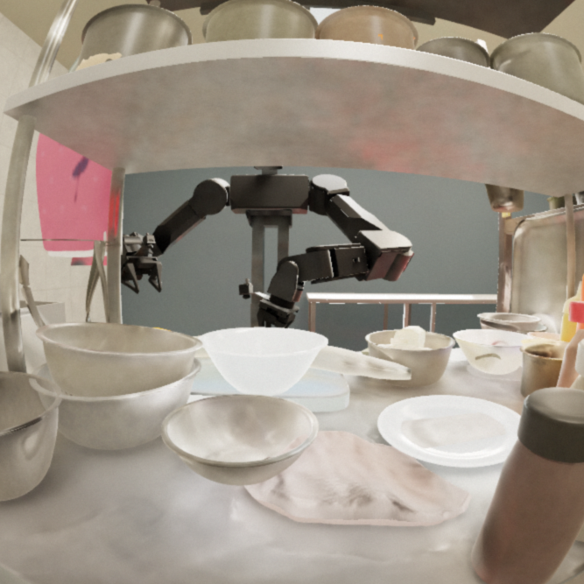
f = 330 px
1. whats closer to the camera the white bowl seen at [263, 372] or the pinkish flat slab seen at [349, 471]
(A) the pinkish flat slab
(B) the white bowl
(A) the pinkish flat slab
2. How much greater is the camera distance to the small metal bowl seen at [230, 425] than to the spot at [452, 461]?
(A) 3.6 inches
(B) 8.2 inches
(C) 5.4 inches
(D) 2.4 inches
(A) 3.6 inches
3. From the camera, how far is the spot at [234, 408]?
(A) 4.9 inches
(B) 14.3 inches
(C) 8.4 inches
(B) 14.3 inches
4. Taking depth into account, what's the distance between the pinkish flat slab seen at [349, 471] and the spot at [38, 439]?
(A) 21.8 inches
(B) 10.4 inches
(B) 10.4 inches
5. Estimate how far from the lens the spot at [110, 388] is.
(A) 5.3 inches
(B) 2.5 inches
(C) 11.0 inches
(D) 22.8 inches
(C) 11.0 inches
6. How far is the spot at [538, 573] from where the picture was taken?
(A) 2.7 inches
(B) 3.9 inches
(B) 3.9 inches
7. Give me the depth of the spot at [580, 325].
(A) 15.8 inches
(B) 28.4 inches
(A) 15.8 inches
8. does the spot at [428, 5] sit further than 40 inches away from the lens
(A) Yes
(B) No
(B) No
